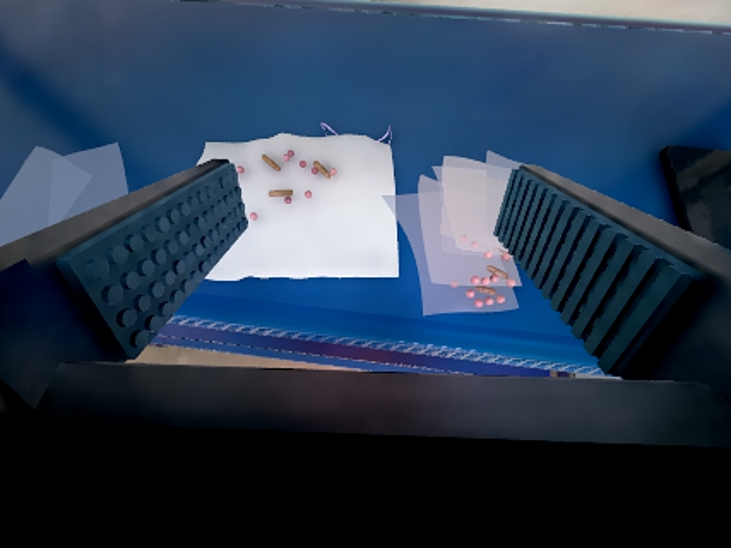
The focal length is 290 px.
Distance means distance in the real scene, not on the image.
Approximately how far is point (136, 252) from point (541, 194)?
0.090m

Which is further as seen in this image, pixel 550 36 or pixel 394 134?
pixel 550 36

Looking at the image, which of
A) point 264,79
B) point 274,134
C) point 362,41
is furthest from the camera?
point 362,41

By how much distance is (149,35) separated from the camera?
328mm

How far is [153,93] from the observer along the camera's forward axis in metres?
0.296

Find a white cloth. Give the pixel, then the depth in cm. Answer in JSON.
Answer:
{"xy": [327, 226], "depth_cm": 24.2}

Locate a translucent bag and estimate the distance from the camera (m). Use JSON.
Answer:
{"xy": [440, 261], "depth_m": 0.218}

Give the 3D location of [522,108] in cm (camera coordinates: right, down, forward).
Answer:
(15.7, -16.6, 29.2)

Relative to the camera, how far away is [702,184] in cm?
25.2

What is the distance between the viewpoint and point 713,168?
0.258 metres

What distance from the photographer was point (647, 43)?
1.075 feet

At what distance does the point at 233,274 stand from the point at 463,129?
250 mm

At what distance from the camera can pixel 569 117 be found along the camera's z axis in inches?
11.36

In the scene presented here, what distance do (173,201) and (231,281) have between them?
6.96 inches

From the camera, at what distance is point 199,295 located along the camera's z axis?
0.726ft

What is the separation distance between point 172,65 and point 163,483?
42.7 centimetres

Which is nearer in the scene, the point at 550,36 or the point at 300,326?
the point at 300,326

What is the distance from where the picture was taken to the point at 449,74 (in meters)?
0.308

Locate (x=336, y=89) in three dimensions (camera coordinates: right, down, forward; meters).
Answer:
(-0.031, -0.191, 0.299)
